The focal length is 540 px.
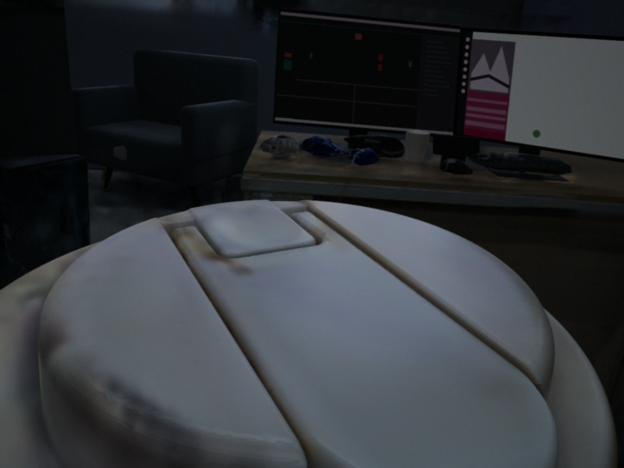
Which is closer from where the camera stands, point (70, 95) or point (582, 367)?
point (582, 367)

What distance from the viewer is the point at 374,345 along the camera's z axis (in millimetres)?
50

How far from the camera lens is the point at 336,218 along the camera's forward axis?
7.9 centimetres

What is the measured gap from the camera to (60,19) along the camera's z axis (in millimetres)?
1599

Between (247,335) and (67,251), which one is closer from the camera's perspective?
(247,335)

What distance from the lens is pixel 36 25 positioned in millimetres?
1576

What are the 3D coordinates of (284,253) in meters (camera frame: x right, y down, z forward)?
(-0.003, 0.002, 0.067)

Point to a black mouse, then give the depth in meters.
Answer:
(456, 165), 1.485 meters

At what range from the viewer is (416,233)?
76 millimetres

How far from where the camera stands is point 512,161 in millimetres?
1566

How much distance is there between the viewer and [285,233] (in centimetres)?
7.4

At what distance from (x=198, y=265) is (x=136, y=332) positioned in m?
0.01

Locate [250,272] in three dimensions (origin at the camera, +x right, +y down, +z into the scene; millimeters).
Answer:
(-7, 4, 62)

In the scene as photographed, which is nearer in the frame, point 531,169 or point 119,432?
point 119,432

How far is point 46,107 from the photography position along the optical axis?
5.447 ft

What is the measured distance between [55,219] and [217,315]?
1.83m

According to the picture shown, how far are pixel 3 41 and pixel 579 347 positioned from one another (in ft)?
6.02

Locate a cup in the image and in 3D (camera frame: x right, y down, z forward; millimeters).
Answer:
[418, 138], at (328, -292, 1656)

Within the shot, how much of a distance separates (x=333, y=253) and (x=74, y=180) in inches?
71.92
